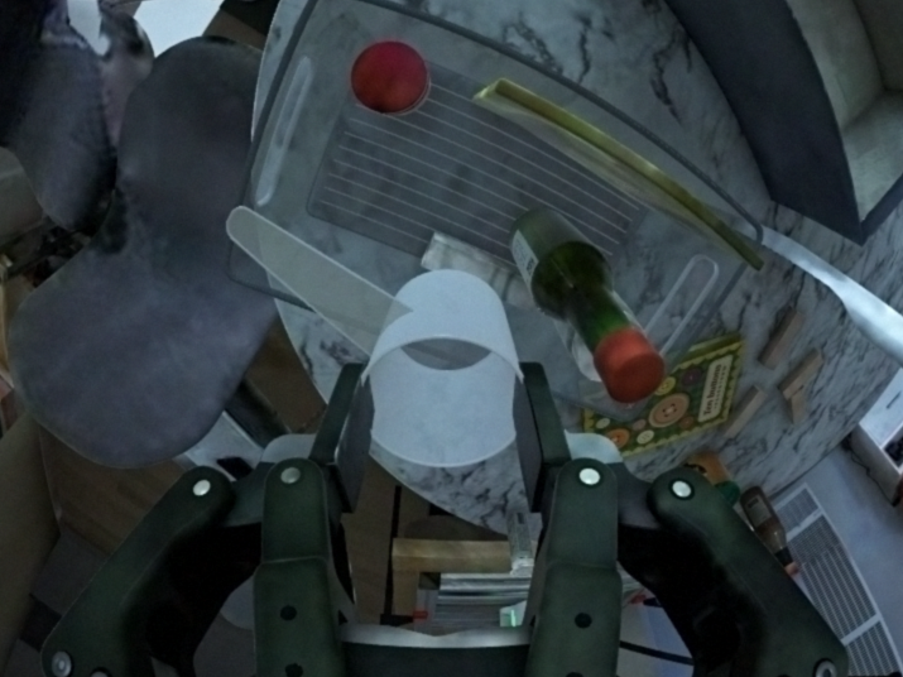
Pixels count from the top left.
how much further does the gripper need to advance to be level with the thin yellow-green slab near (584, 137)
Approximately 0.04 m

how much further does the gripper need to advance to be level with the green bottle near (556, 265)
Approximately 0.10 m

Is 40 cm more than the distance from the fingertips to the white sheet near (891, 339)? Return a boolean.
True

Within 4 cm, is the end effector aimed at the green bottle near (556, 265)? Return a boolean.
False

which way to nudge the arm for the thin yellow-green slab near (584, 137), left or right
Right

